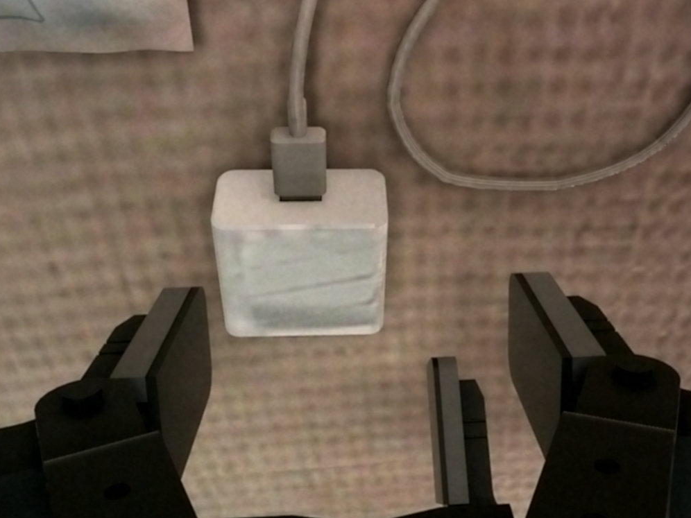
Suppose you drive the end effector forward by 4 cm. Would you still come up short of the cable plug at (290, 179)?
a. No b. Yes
b.
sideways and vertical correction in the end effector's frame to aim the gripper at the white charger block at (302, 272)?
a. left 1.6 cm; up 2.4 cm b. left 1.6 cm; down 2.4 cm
b.
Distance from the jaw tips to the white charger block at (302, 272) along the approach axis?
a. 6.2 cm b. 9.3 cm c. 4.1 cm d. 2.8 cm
b.
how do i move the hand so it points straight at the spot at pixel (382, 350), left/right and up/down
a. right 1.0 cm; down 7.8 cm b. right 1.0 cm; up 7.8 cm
a.
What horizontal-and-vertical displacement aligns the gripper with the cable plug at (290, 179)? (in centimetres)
left 1.9 cm; up 0.6 cm
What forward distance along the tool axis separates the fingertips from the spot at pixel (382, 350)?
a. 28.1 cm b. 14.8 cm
b.
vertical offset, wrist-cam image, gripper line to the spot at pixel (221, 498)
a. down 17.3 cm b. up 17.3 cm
a.
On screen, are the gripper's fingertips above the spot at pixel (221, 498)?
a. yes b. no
a.
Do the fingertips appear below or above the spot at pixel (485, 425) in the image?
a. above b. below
a.
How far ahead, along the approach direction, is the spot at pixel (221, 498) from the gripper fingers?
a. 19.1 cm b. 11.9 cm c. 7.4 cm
a.
